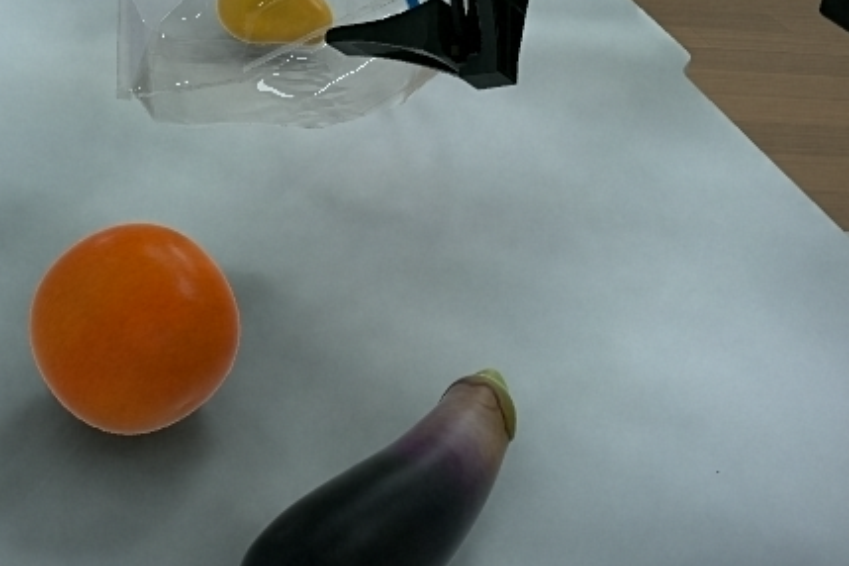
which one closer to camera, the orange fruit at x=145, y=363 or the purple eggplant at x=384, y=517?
Should be the purple eggplant.
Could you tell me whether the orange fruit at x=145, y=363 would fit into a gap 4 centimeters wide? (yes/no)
no
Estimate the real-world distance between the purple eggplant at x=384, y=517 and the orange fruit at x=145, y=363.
Roughly 10.0 centimeters in a straight line.
